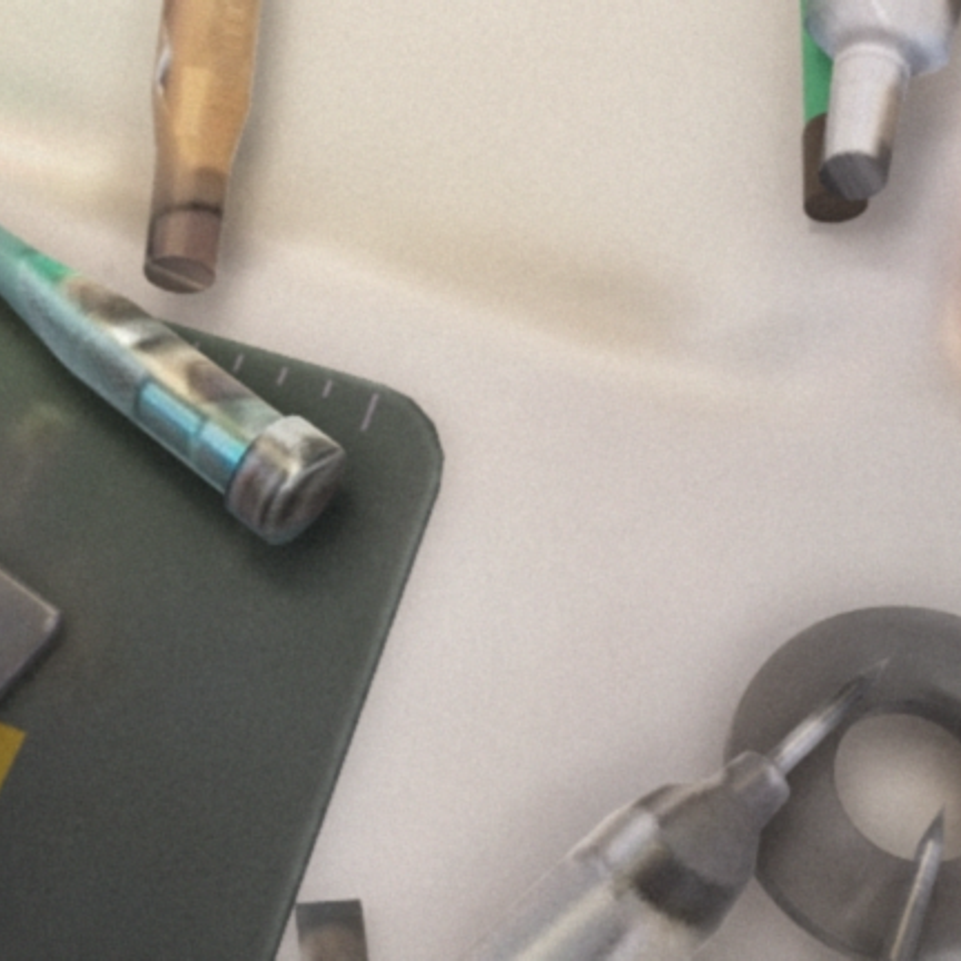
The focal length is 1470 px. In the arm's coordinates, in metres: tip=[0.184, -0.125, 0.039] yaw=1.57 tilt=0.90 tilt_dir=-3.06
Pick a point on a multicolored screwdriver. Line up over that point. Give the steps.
Multicolored screwdriver: pixel (234, 450)
Where the gripper would land: (432, 859)
Offset right in the picture: about -0.026 m
Offset up in the picture: about 0.057 m
Picture right, in the arm's axes = (cos(yaw), sin(yaw)) = (cos(1.57), sin(1.57)) = (0.001, 1.000)
Picture up, in the arm's axes = (-sin(yaw), cos(yaw)) = (-1.000, 0.001)
Move = offset right * picture right + offset up * picture up = -0.026 * (0.001, 1.000) + 0.057 * (-1.000, 0.001) = (-0.057, -0.026) m
Goal = tip + move = (0.184, -0.125) + (-0.057, -0.026) = (0.127, -0.151) m
Distance to move = sqrt((-0.057)^2 + (-0.026)^2) = 0.063 m
Lined up before moving (within 0.02 m)? 0.063 >= 0.02, so no
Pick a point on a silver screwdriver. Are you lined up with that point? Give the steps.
Silver screwdriver: pixel (915, 910)
Where the gripper would land: (432, 859)
Offset right in the picture: about 0.062 m
Offset up in the picture: about -0.009 m
Picture right, in the arm's axes = (cos(yaw), sin(yaw)) = (cos(1.57), sin(1.57)) = (0.001, 1.000)
Picture up, in the arm's axes = (-sin(yaw), cos(yaw)) = (-1.000, 0.001)
Move = offset right * picture right + offset up * picture up = 0.062 * (0.001, 1.000) + (-0.009) * (-1.000, 0.001) = (0.009, 0.062) m
Goal = tip + move = (0.184, -0.125) + (0.009, 0.062) = (0.193, -0.063) m
Distance to move = sqrt(0.009^2 + 0.062^2) = 0.063 m
Lined up (within 0.02 m)? 0.063 >= 0.02, so no
